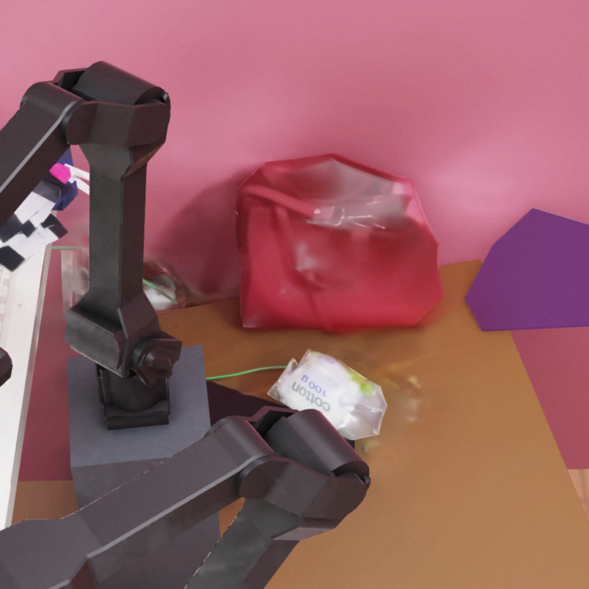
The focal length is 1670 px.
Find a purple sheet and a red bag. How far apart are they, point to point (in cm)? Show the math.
Purple sheet: pixel (538, 293), depth: about 208.2 cm
Red bag: pixel (314, 226), depth: about 197.5 cm
Difference across the image: about 29.0 cm
Depth difference = 208.2 - 197.5 = 10.7 cm
Distance = sqrt(difference across the image^2 + depth difference^2) = sqrt(29.0^2 + 10.7^2) = 30.9 cm
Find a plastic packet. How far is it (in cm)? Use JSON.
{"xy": [306, 380], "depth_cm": 193.7}
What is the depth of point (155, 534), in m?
1.138
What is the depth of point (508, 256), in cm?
209.8
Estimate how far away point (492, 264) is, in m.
2.100
